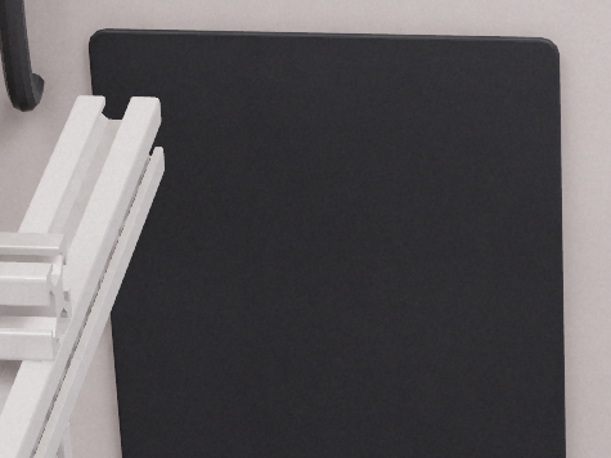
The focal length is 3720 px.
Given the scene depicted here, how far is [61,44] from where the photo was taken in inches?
46.65

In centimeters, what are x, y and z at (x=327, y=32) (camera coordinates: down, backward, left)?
(-6.2, -116.9, -0.7)

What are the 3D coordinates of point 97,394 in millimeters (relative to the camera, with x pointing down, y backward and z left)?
(55, -1246, 70)

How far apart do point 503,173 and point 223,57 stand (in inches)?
3.79

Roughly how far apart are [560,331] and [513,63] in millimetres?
97

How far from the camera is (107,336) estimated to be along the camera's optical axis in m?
1.234

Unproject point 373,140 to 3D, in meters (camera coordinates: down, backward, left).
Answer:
(-0.028, -1.183, -0.022)

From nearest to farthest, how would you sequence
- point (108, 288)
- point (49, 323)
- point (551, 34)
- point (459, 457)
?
point (49, 323), point (108, 288), point (551, 34), point (459, 457)

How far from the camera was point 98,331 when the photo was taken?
2.668 ft

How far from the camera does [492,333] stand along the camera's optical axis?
1.210 meters

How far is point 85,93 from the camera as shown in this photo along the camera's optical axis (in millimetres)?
1192

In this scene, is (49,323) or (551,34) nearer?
(49,323)

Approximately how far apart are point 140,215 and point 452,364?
373 millimetres

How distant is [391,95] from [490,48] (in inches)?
1.43

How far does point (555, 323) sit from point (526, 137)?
0.223 ft

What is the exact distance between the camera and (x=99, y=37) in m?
1.179

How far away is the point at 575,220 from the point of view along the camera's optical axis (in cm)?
118.9

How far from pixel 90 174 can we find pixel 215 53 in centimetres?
32.3

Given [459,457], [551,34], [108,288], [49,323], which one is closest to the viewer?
[49,323]

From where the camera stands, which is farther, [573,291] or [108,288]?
[573,291]

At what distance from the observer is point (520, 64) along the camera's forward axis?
116.2 centimetres

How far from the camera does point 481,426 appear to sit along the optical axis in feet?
4.027

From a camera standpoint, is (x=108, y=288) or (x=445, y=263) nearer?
(x=108, y=288)
